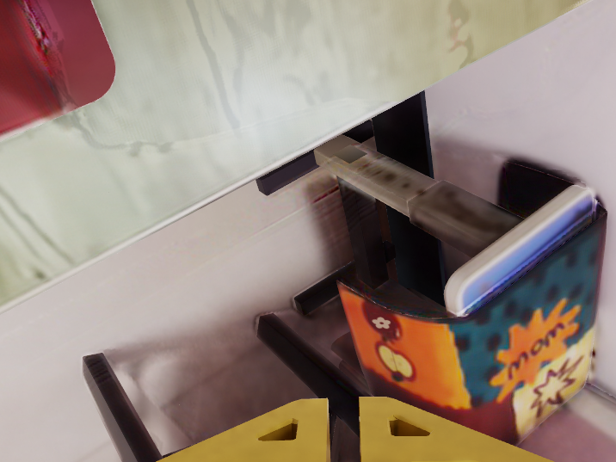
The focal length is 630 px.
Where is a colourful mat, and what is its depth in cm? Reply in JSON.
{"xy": [520, 344], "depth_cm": 75.8}
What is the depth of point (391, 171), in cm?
90.4
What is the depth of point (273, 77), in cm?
36.7
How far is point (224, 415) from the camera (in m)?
1.140
